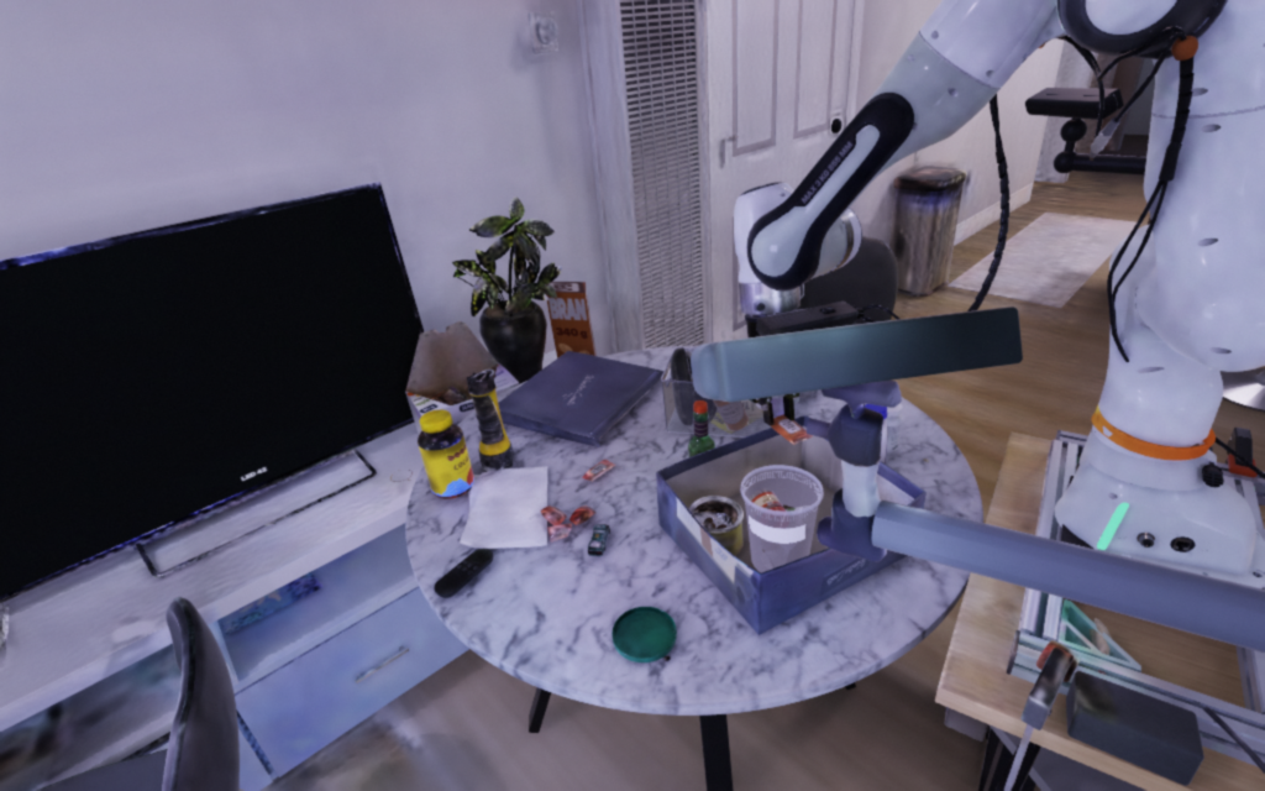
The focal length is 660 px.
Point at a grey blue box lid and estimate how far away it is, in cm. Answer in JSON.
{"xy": [579, 404], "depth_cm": 145.3}
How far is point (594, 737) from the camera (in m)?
1.593
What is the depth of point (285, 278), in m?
1.407
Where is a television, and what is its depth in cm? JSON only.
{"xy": [264, 359], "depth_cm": 141.7}
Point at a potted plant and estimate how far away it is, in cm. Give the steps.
Pixel: (516, 351)
Endpoints: (470, 311), (560, 271)
Apparent span = √((560 - 470)² + (311 - 271)²) = 98 px
Physical span ≈ 26.1 cm
Depth = focal length × physical span / apparent span = 660 × 26.1 / 98 = 175.8 cm
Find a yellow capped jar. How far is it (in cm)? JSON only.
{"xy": [441, 457], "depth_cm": 118.2}
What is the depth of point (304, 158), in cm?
156.9
